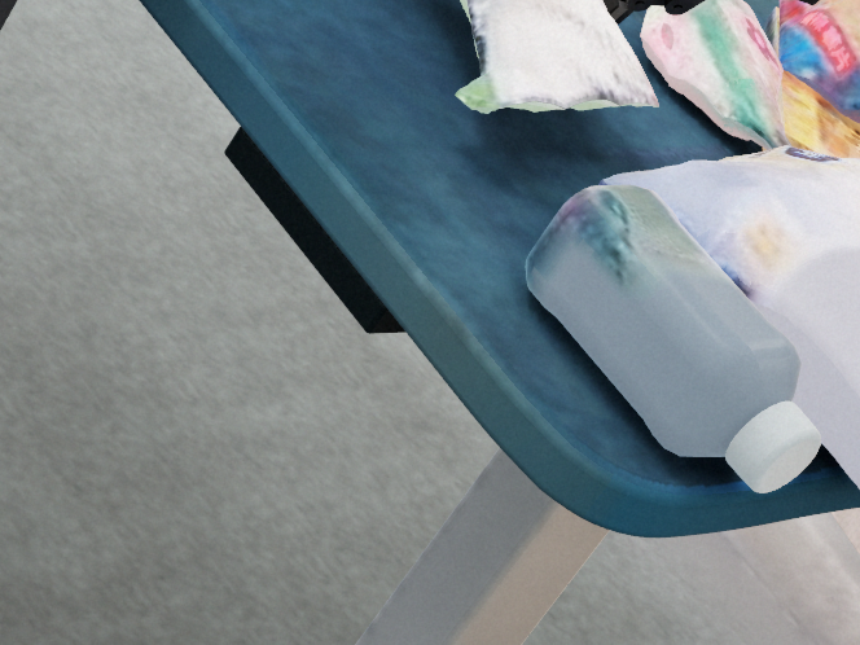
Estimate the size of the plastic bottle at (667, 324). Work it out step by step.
Physical size ≈ 12.2 cm
Opposite edges: (564, 203), (749, 420)
Size in the image = √((749 - 564)² + (420 - 203)²) = 285 px
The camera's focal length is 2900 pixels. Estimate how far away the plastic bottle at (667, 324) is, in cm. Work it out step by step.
Distance from the camera = focal length · physical size / size in the image = 2900 · 12.2 / 285 = 124.1 cm
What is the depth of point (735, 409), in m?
1.179
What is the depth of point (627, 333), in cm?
120.5
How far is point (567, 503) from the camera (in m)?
1.183
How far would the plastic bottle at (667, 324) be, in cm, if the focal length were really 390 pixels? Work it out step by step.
Distance from the camera = focal length · physical size / size in the image = 390 · 12.2 / 285 = 16.7 cm
